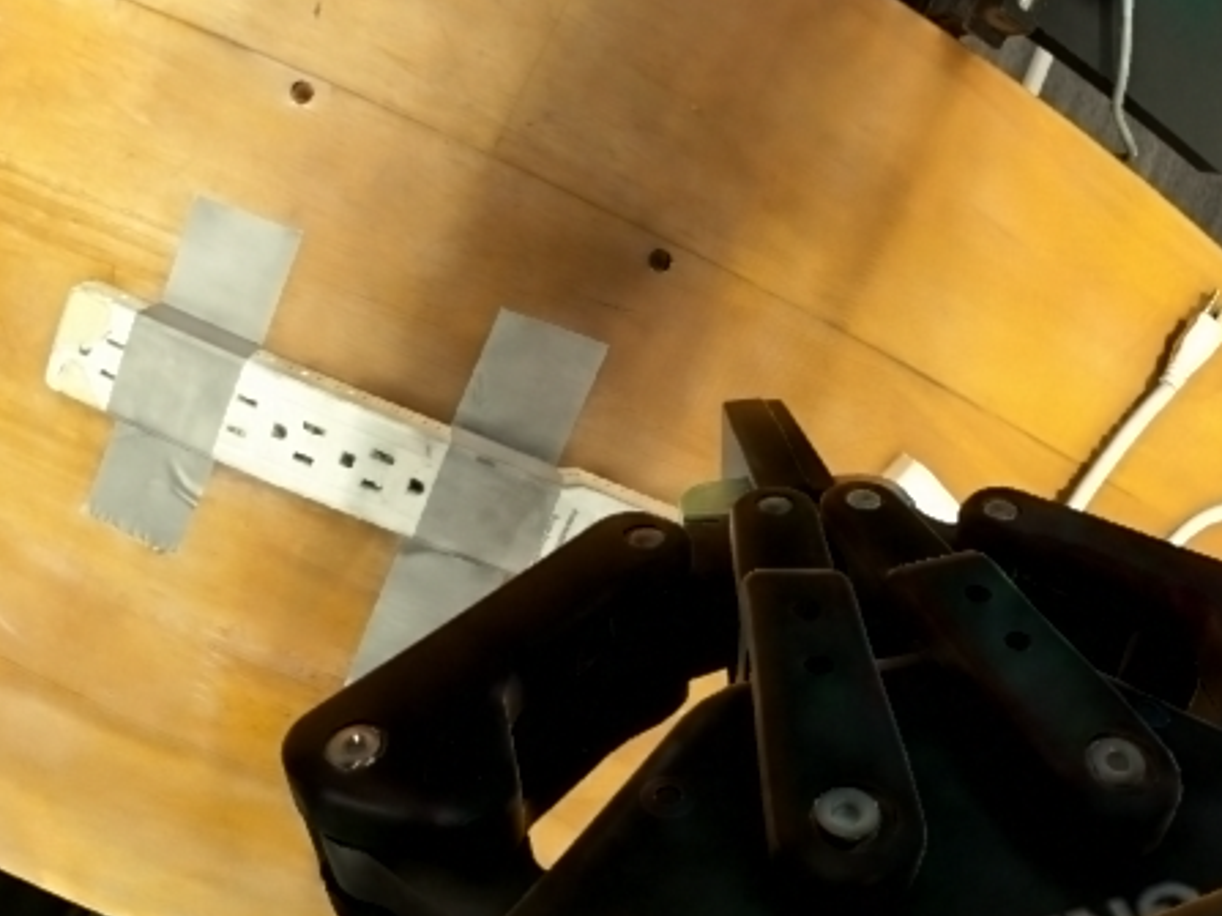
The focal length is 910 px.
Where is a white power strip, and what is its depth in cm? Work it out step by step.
Location: (299, 416)
Opposite edges: (232, 402), (431, 483)
Size in the image = sqrt((431 - 232)**2 + (483 - 402)**2) = 215 px
Physical size ~ 8.3 cm
Distance = focal length * physical size / size in the image = 910 * 8.3 / 215 = 35.1 cm
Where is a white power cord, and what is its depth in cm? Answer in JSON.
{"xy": [1190, 356], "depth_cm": 39.1}
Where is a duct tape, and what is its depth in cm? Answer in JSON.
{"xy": [151, 490], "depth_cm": 35.4}
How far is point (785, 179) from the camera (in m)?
0.36
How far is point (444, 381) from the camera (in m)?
0.36
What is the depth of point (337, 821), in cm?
7.4
